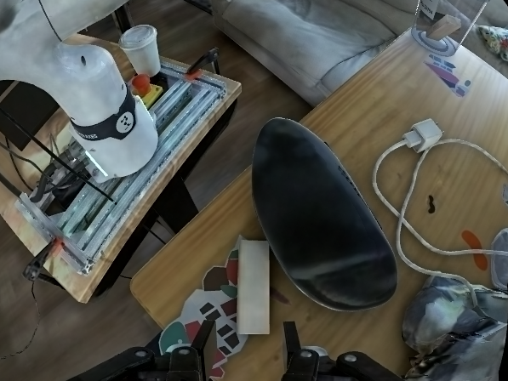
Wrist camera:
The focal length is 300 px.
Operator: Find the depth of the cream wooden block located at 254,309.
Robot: About 21.4 cm
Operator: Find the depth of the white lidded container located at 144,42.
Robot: About 55.2 cm
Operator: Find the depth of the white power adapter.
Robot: About 27.7 cm
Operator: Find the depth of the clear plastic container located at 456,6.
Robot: About 29.2 cm
